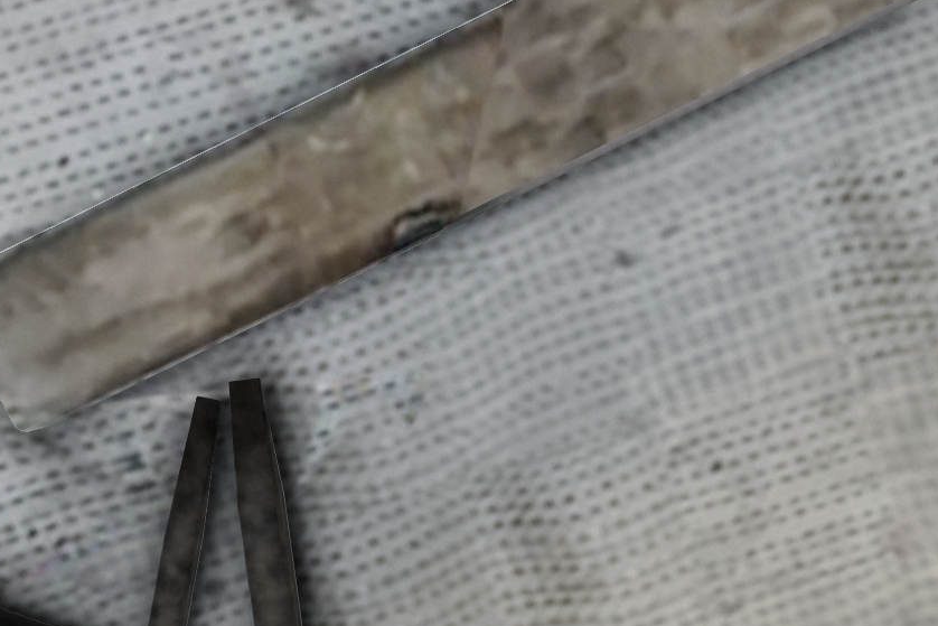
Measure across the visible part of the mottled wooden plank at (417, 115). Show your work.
Physical size ≈ 3.7 cm
Opposite edges: (390, 59), (469, 220)
Size in the image = √((469 - 390)² + (220 - 59)²) = 179 px
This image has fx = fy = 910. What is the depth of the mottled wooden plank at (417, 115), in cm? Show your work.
Distance = focal length × physical size / size in the image = 910 × 3.7 / 179 = 18.8 cm
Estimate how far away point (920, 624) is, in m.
0.210
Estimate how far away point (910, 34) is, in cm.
20.3
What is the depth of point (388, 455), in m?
0.206
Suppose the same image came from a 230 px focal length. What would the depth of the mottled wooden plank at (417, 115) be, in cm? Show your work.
Distance = focal length × physical size / size in the image = 230 × 3.7 / 179 = 4.8 cm
